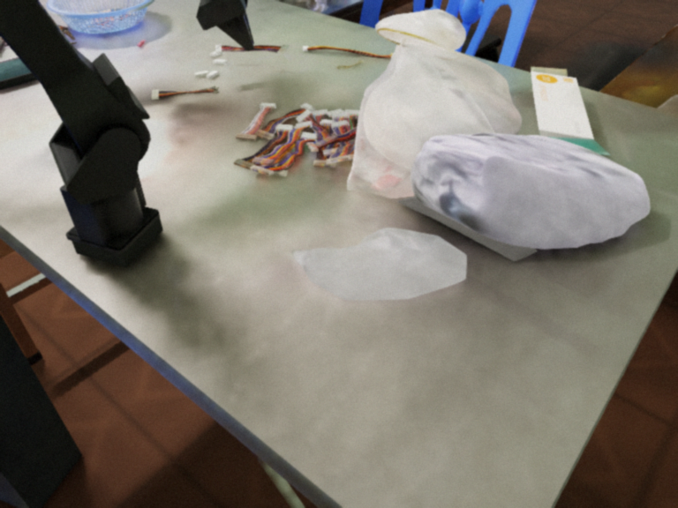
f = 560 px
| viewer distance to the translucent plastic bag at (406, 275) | 514 millimetres. |
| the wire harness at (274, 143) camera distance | 709 millimetres. |
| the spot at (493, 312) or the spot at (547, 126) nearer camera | The spot at (493, 312). |
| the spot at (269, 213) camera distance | 602 millimetres. |
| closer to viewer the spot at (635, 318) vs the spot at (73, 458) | The spot at (635, 318). |
